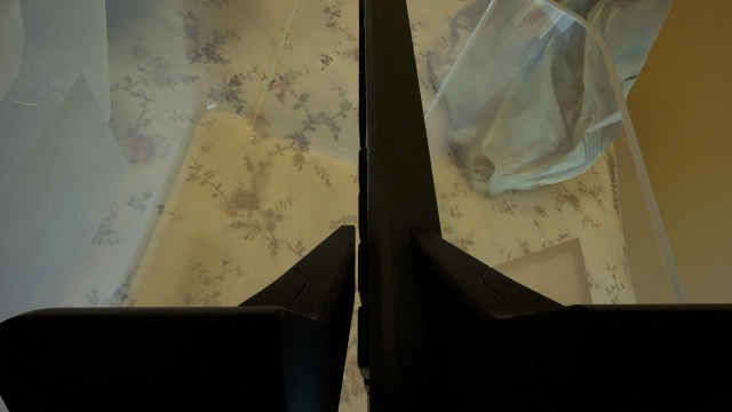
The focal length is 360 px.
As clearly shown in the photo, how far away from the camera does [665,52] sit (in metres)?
0.883

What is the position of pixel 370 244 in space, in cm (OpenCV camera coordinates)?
(0.1, 1.1, 10.2)

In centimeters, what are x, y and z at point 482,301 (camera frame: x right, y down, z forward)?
(1.9, 1.6, 6.1)

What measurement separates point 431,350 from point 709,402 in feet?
0.174

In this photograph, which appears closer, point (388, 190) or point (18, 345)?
point (18, 345)

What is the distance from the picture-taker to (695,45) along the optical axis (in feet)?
2.678

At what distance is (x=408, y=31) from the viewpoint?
0.170 meters

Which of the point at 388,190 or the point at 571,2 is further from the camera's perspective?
the point at 571,2

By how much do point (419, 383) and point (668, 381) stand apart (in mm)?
50

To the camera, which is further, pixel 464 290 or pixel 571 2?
pixel 571 2

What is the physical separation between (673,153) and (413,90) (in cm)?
89.3

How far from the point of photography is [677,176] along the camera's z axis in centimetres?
74.5

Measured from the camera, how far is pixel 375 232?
102 mm

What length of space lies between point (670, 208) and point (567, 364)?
0.912m

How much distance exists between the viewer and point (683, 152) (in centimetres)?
75.2

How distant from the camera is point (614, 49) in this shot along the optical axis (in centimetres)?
46.3

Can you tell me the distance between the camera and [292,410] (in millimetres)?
41
